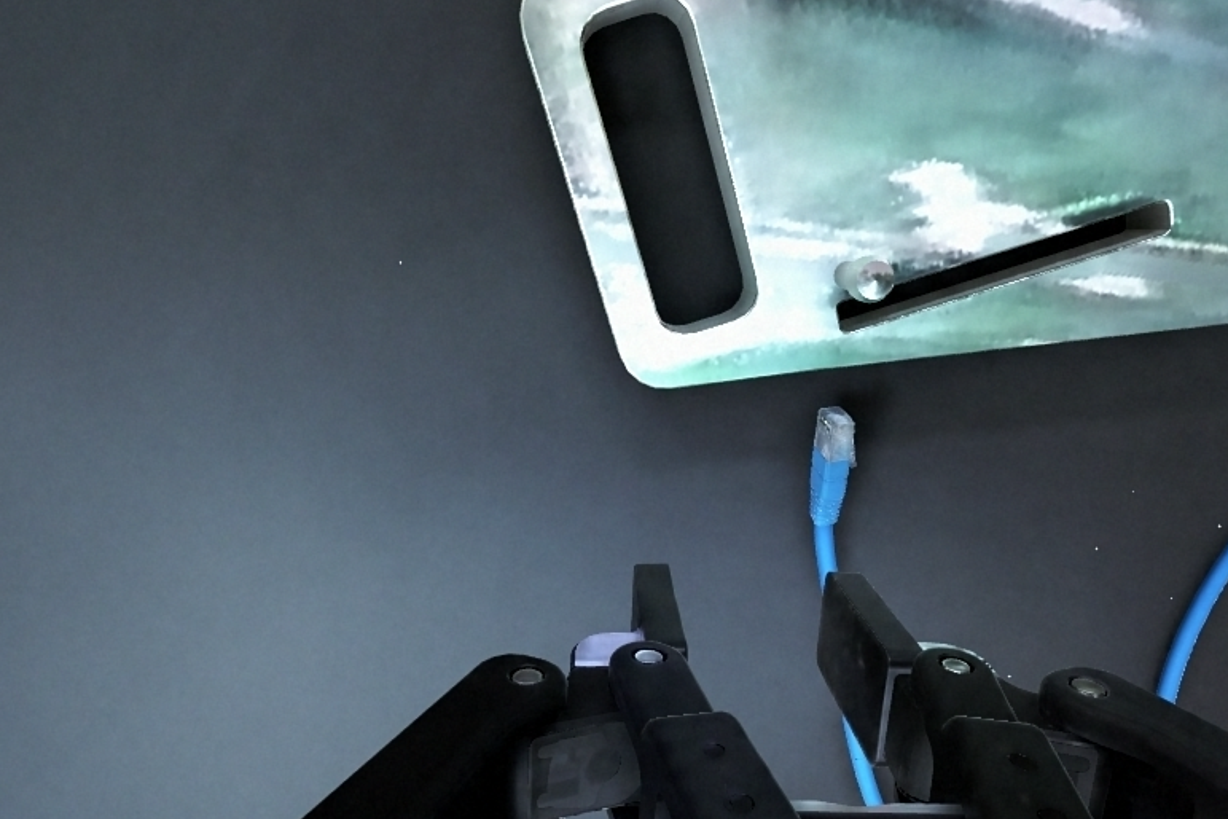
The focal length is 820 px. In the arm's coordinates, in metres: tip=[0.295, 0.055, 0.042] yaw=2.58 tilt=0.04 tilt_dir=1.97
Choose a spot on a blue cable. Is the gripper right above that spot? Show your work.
Blue cable: at (1173, 662)
Going straight down, the gripper lands at: (676, 462)
Offset right in the picture: about 0.188 m
Offset up in the picture: about -0.070 m
Picture right, in the arm's axes = (cos(yaw), sin(yaw)) = (cos(2.58), sin(2.58)) = (-0.846, 0.533)
Picture up, in the arm's axes = (-sin(yaw), cos(yaw)) = (-0.533, -0.846)
Move = offset right * picture right + offset up * picture up = 0.188 * (-0.846, 0.533) + (-0.070) * (-0.533, -0.846) = (-0.122, 0.159) m
Goal = tip + move = (0.295, 0.055) + (-0.122, 0.159) = (0.173, 0.214) m
Length of the move = sqrt((-0.122)^2 + 0.159^2) = 0.200 m
Lined up (within 0.02 m)? 0.200 >= 0.02, so no
